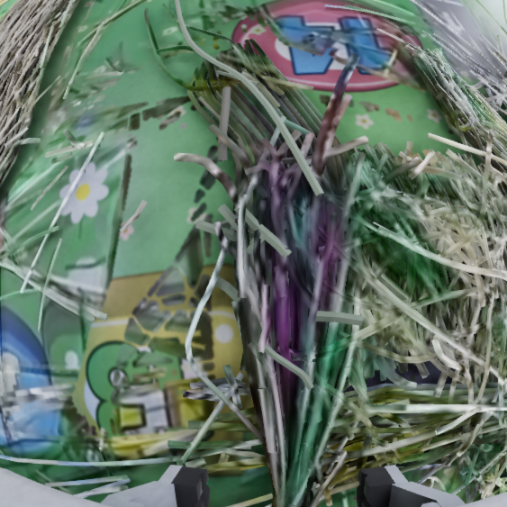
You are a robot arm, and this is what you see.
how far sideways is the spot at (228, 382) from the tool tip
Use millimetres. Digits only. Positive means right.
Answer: -29
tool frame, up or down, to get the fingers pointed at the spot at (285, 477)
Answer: down
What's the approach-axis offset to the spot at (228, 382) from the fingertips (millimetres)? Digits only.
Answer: 48
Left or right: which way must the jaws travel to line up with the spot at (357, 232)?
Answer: right
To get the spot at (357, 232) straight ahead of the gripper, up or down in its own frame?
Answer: up
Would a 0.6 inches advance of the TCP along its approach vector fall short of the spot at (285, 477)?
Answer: yep
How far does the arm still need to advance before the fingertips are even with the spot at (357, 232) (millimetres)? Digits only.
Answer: 34
